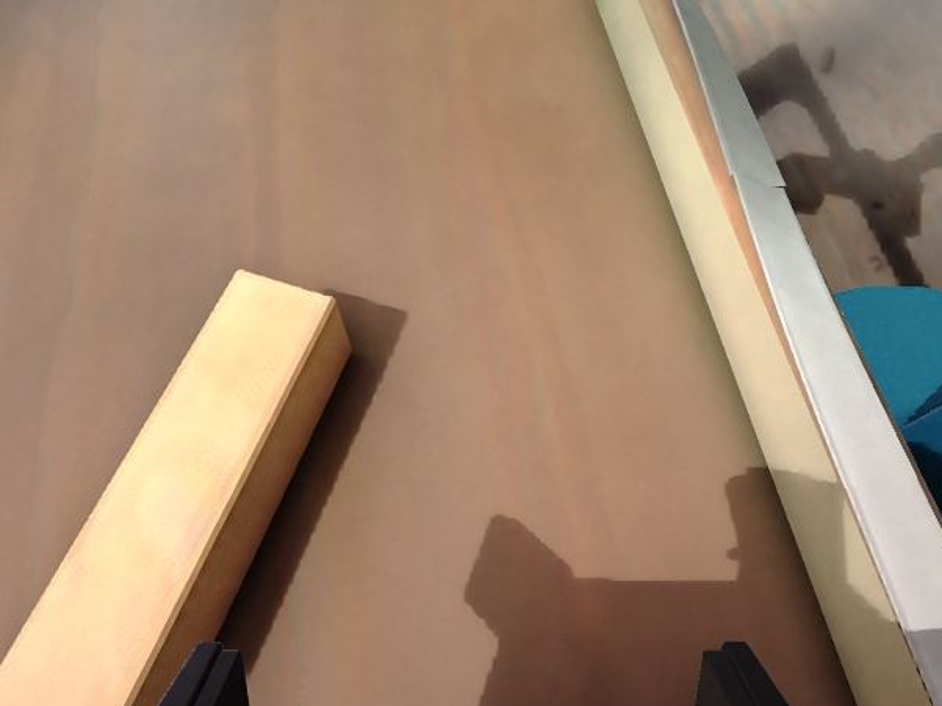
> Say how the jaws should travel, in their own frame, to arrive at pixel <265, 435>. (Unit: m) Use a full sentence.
It's 0.055 m to the left, 0.012 m up and 0.077 m forward in the gripper's frame.
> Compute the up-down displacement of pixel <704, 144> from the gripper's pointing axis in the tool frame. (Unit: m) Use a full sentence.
In the gripper frame, the vertical correction needed to align with pixel <704, 144> is 0.088 m up.
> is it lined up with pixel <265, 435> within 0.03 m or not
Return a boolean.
False
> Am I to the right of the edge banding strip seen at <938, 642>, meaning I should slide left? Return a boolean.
False
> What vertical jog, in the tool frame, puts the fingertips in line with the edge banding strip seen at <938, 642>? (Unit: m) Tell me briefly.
Move 0.024 m down.
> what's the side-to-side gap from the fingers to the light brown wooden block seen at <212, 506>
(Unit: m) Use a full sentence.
Compared with the fingertips, the light brown wooden block seen at <212, 506> sits off to the side by 0.066 m to the left.
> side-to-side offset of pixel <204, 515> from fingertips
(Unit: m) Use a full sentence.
For the fingers to line up with pixel <204, 515>, the hand should shift 0.068 m to the left.
